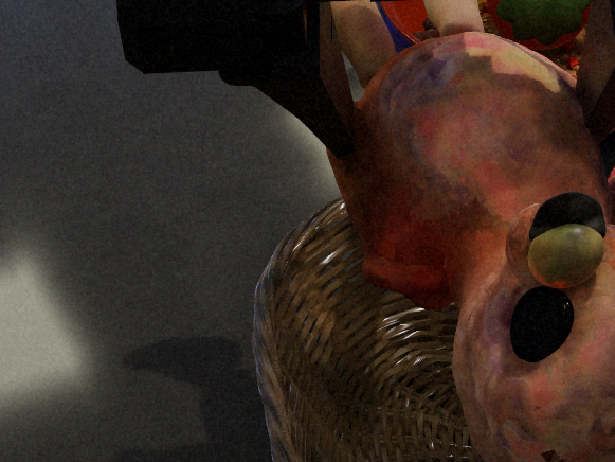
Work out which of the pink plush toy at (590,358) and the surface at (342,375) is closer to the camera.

The pink plush toy at (590,358)

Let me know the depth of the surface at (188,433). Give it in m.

0.735m

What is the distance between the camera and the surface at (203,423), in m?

0.739m

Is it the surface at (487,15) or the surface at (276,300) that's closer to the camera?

The surface at (276,300)

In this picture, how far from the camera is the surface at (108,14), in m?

0.930m

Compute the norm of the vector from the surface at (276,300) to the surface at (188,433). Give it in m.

0.062m

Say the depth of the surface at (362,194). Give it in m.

0.633m

